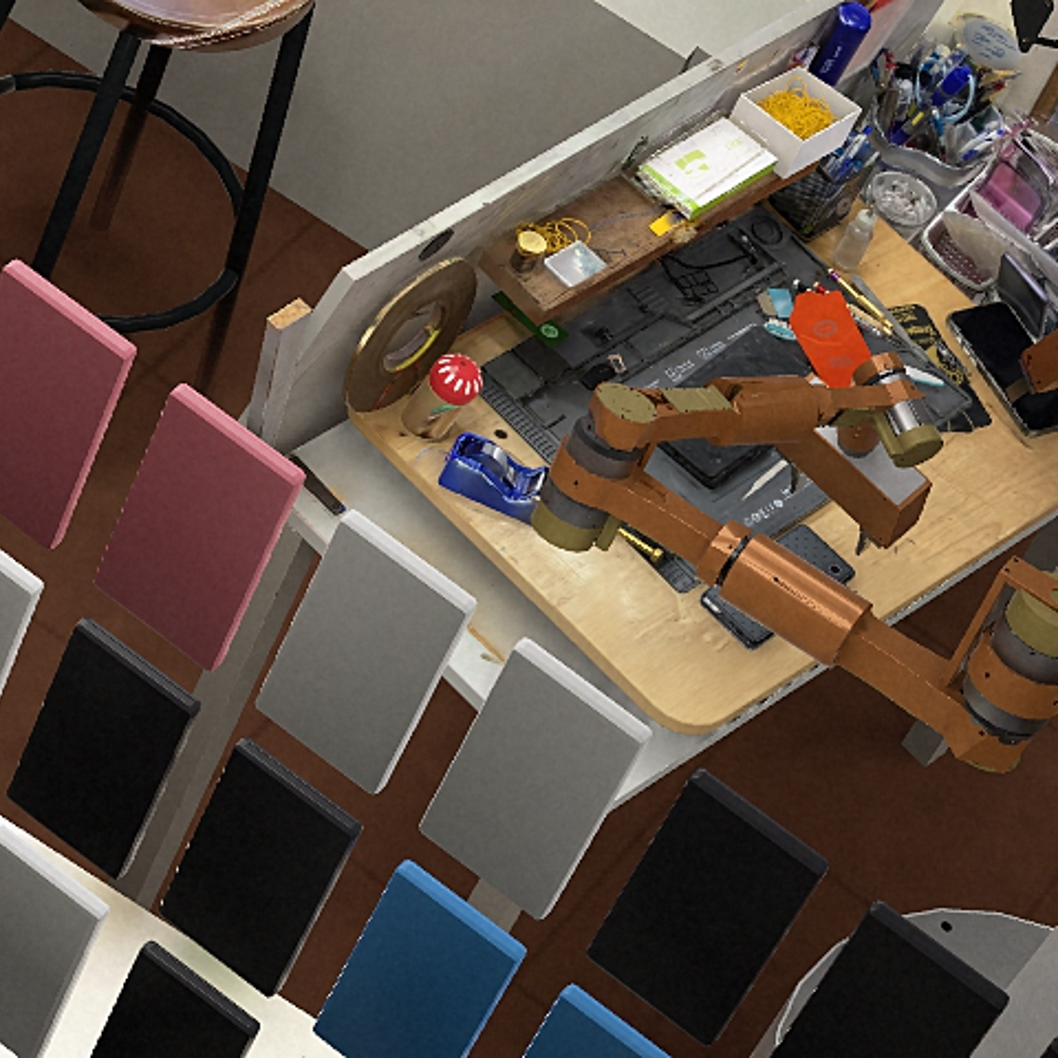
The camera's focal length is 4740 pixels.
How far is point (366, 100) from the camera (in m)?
5.675
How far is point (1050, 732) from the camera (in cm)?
565.8
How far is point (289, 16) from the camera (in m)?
5.025
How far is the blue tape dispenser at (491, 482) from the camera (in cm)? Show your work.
Actual size ≈ 5.3 cm
Edges: (482, 504), (504, 454)
Size in pixels = √((504 - 482)² + (504 - 454)²) = 55 px
Distance = focal length × actual size / size in pixels = 4740 × 5.3 / 55 = 456.8 cm
